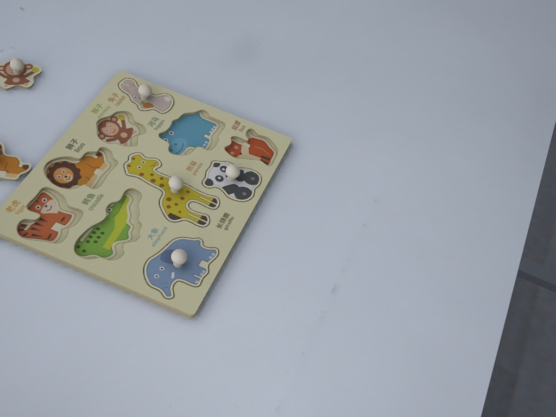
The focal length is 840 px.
1. What's the z-distance of the animal puzzle board at pixel 64,222 from the camera? Answer in a sentence.
Judging by eye, the animal puzzle board at pixel 64,222 is 668 millimetres from the camera.
2. am i right that point 149,226 is further from camera than point 459,153
No.
3. how far away is point 406,264 from the animal puzzle board at pixel 64,222
Answer in a sentence.
Measured in 3D, the distance from the animal puzzle board at pixel 64,222 to point 406,264 is 284 millimetres.
4. Depth estimate for point 192,151, please. Tell me briefly.
In camera coordinates, point 192,151 has a depth of 744 millimetres.
